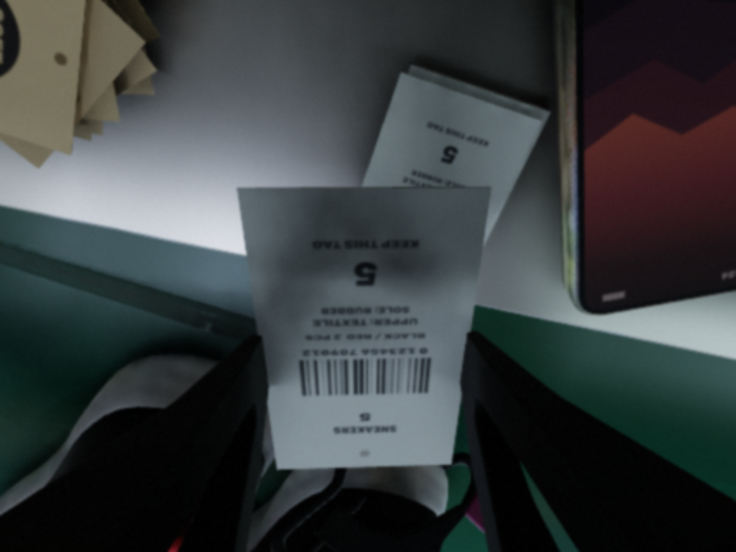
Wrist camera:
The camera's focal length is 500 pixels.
How far away does the white barcode tag at (361, 330) sit from the point where this was shot?
Answer: 10.9 centimetres
For this image, determine the depth of the beige card at (97, 69).
Answer: 12.2 centimetres
Quick one: how much further out is the spot at (652, 254) than the spot at (434, 246)?
Answer: 7.2 centimetres
How far from the camera would you say the spot at (40, 258) is?
Answer: 20.8 centimetres
Report the depth value at the spot at (681, 462).
Answer: 29.0 centimetres
Tell me whether the spot at (324, 367) is closer to the camera than the spot at (478, 113).
Answer: yes
The spot at (223, 117): less than 6 centimetres from camera?
Answer: no
